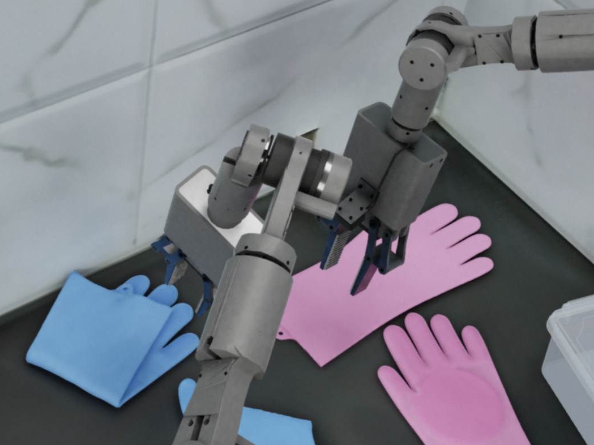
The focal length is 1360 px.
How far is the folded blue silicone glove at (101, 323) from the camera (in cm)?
156.8
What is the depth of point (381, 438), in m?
1.551
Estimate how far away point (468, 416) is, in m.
1.582
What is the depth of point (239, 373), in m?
1.061
